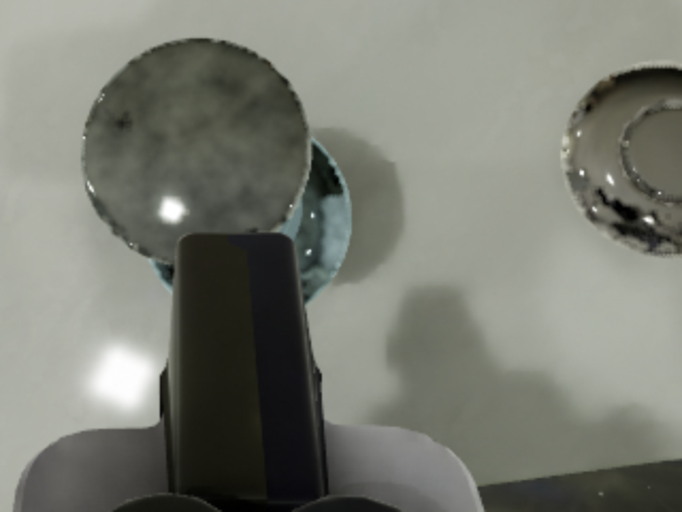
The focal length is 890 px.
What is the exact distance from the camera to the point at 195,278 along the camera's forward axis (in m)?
0.085

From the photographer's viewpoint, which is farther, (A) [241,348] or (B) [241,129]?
(B) [241,129]

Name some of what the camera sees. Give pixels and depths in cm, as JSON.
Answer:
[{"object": "round metal fixture", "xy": [657, 144], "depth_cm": 21.6}, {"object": "shiny metal cylinder", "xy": [197, 118], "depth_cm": 14.0}]

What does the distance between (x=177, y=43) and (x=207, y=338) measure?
0.260 ft

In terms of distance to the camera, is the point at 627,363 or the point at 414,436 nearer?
the point at 414,436

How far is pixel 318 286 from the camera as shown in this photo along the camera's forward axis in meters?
0.216

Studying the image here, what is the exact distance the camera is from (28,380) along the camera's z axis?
0.704 feet

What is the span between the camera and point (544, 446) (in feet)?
0.706

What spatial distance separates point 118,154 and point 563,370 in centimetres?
12.3

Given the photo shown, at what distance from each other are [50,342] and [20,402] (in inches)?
0.65

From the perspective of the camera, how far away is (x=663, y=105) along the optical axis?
21.8 cm

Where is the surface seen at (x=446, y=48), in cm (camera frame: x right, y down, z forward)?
(2.6, -5.2, 22.6)

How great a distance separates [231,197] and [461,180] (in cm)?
9.5

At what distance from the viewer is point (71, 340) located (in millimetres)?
216

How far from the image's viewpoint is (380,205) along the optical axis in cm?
22.1

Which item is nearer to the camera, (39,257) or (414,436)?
(414,436)

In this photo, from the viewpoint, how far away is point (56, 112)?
223mm

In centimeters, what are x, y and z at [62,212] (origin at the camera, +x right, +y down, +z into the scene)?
(-7.1, -1.1, 22.0)
